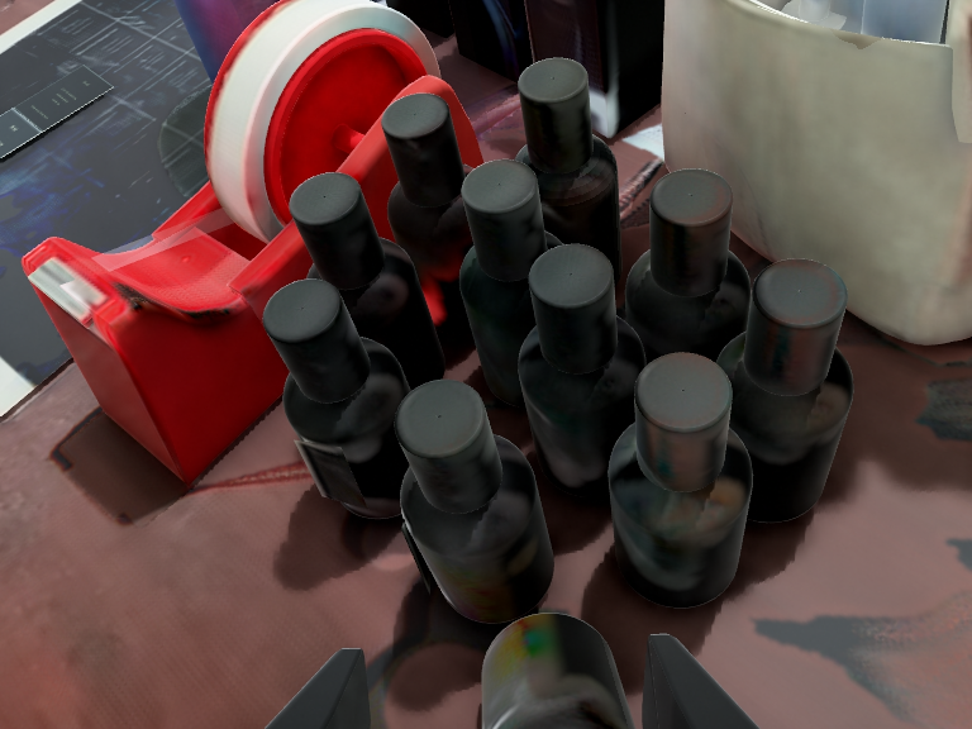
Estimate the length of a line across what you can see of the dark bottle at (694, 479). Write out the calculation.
Physical size ≈ 3.5 cm
Edge pixels: (608, 487), (752, 474)
Apparent size = √((752 − 608)² + (487 − 474)²) = 145 px
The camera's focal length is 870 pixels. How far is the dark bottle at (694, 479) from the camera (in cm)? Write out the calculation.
Distance from the camera = focal length × physical size ÷ apparent size = 870 × 3.5 ÷ 145 = 21.0 cm
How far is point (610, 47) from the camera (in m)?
0.334
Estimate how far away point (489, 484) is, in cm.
20.7
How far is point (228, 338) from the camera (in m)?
0.280
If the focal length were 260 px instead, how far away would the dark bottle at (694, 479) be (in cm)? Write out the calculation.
Distance from the camera = focal length × physical size ÷ apparent size = 260 × 3.5 ÷ 145 = 6.3 cm
